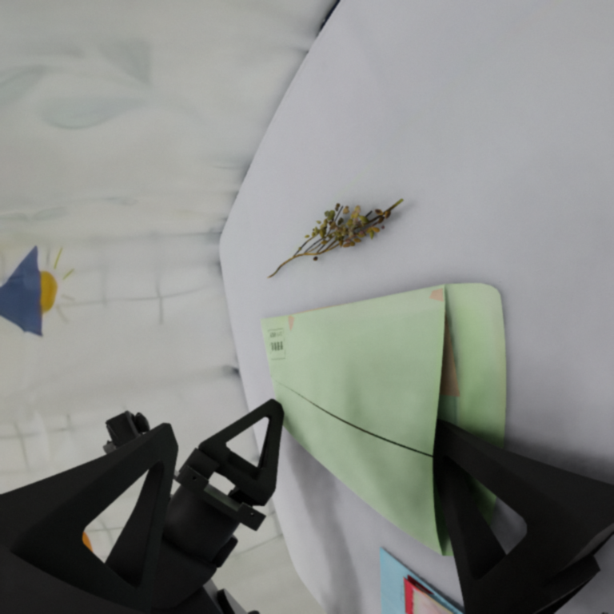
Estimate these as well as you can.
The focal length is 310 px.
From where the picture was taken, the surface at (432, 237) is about 9.9 cm away.
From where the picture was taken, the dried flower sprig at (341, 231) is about 13.4 cm away.
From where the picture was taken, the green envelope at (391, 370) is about 11.2 cm away.
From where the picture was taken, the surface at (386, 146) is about 11.0 cm away.
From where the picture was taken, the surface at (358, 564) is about 18.5 cm away.
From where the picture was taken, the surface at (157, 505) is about 8.1 cm away.
